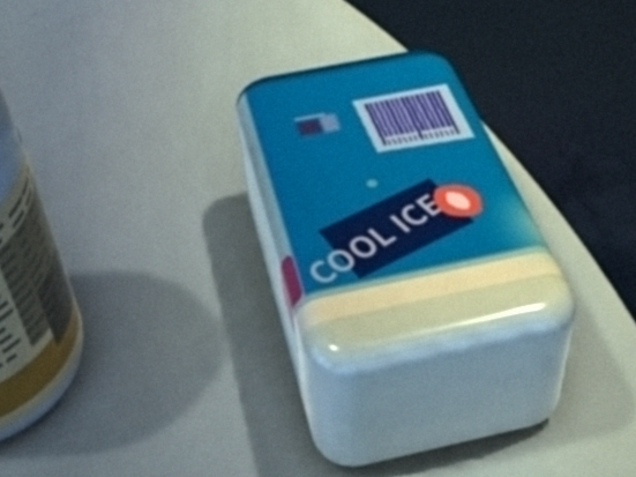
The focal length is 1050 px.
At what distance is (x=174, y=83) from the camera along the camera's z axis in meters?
0.339

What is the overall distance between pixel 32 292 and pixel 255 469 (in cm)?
6.2

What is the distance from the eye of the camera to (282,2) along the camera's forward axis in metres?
0.368

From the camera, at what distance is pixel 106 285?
278 mm

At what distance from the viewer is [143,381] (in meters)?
0.255

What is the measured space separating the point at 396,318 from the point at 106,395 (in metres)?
0.081

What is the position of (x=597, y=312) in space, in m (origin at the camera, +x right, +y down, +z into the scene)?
(0.070, 0.019, 0.262)

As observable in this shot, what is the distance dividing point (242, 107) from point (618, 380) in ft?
0.370

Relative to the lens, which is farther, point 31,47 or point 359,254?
point 31,47

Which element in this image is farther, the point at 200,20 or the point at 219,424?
the point at 200,20

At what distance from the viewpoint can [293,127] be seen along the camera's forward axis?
25.5cm

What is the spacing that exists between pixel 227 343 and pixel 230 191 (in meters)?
0.056

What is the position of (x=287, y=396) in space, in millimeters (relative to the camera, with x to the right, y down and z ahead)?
(-7, 38, 249)

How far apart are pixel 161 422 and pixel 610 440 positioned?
10.3cm

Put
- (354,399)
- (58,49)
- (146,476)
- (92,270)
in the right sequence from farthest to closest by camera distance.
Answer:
(58,49) → (92,270) → (146,476) → (354,399)

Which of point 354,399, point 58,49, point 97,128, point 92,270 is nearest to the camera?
point 354,399

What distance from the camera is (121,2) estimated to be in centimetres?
37.3

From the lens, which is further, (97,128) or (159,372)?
(97,128)

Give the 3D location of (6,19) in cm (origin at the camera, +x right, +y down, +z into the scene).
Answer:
(-10.8, -7.6, 37.0)

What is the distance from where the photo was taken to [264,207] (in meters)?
0.242

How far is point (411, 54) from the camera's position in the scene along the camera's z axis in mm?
273

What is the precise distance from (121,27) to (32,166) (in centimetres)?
7.3

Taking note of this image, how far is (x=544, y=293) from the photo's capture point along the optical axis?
21.4cm
